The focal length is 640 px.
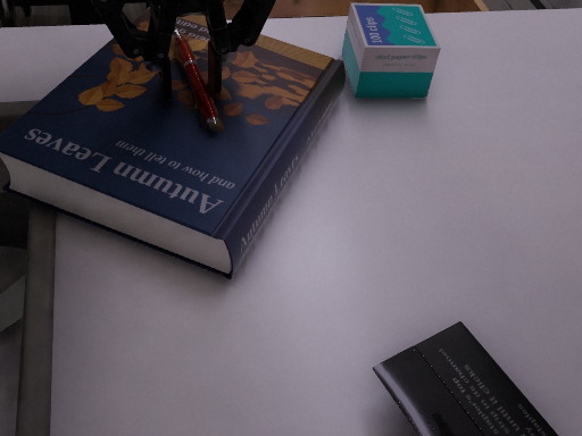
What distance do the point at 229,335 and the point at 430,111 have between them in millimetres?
308

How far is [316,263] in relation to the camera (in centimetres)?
47.7

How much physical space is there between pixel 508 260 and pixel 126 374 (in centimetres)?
29.4

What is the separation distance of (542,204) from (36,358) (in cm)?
40.8

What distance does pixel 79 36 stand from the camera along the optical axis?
636 millimetres

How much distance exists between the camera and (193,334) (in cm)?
42.8

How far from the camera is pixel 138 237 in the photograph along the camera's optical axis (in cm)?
47.0

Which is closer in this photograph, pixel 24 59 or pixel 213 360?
pixel 213 360

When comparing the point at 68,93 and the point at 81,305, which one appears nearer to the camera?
the point at 81,305

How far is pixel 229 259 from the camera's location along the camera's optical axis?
0.444m

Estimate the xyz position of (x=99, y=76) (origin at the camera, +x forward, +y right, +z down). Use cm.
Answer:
(52.7, -15.7, -11.6)

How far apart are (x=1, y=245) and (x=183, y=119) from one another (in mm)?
308

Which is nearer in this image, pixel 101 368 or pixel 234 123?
pixel 101 368

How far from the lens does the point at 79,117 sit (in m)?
0.491

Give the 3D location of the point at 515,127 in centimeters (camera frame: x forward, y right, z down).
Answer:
(60.6, 21.2, -8.5)

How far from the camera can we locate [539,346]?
0.448m

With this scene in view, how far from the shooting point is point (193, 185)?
455mm

